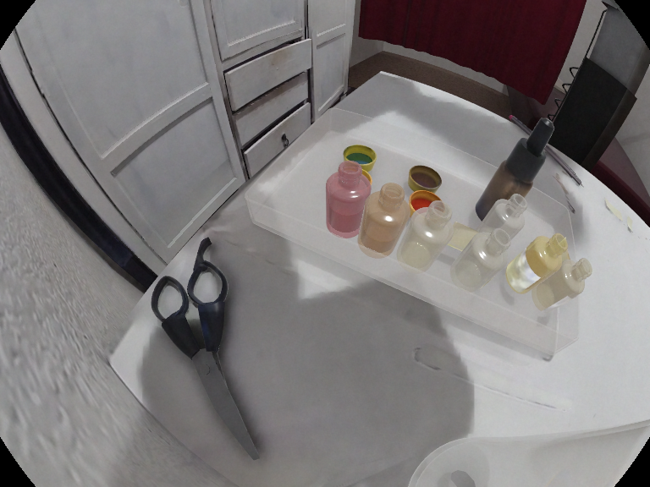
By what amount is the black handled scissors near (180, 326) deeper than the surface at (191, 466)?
0.05 m
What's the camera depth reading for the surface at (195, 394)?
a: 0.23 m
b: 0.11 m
b
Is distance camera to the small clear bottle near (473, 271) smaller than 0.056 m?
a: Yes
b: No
b
